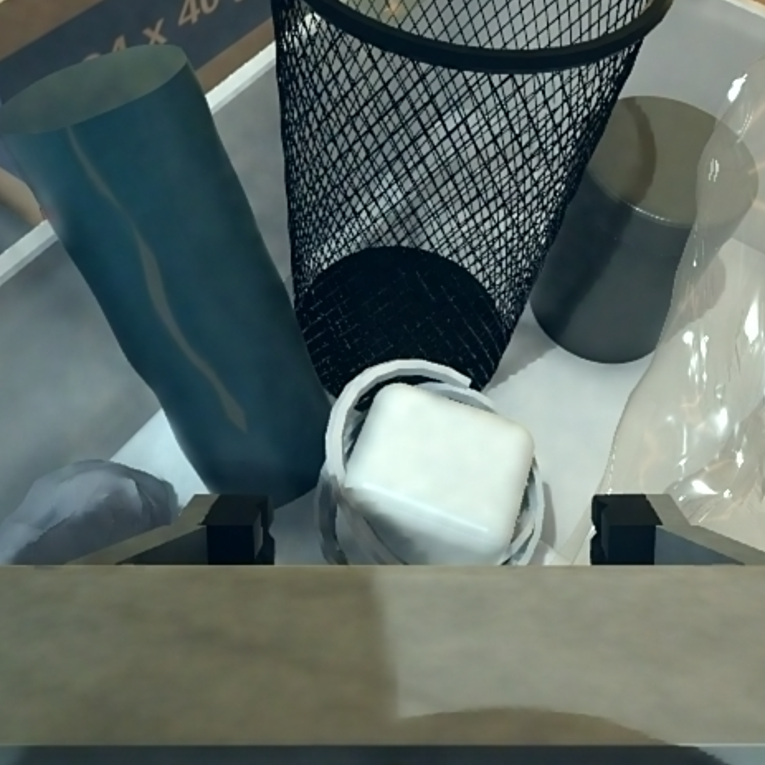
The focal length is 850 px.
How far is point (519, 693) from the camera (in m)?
0.088
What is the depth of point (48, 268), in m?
0.186
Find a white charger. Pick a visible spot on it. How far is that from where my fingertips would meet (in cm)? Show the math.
Where the fingertips would meet: pixel (432, 526), depth ≈ 16.9 cm
White charger: pixel (460, 489), depth ≈ 17.6 cm
Ahead = object depth - fingertip depth = 17.6 - 16.9 = 0.7 cm
Right of the fingertips ≈ 0.6 cm
Down from the fingertips ≈ -0.6 cm
Total distance = √(ahead² + right² + down²) = √(0.7² + 0.6² + (-0.6)²) = 1.1 cm
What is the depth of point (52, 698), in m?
0.087
